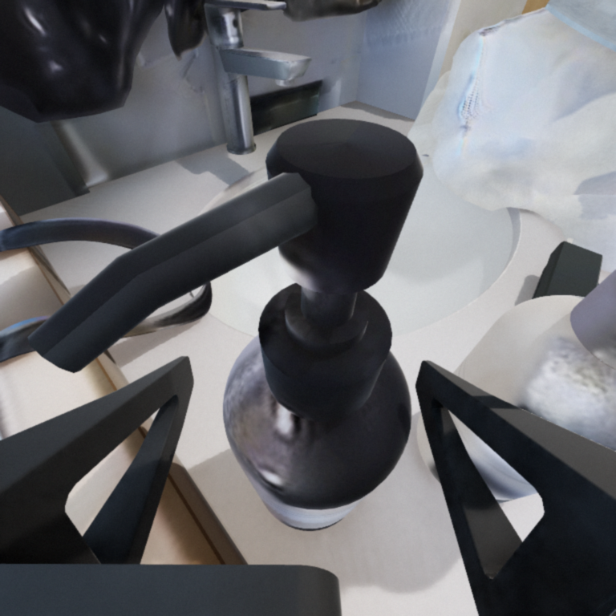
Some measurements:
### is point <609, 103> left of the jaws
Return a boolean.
false

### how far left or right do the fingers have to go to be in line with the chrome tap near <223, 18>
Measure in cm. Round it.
9 cm left

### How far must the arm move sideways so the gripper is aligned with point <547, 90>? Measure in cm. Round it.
27 cm right

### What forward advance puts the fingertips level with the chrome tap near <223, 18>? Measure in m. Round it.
0.34 m

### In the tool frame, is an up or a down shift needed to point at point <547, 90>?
up

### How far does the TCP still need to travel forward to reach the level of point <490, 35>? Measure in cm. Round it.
32 cm

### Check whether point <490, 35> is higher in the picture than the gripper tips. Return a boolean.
true

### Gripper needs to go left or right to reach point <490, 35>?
right

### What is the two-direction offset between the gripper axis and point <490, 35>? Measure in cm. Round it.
19 cm right / 17 cm up

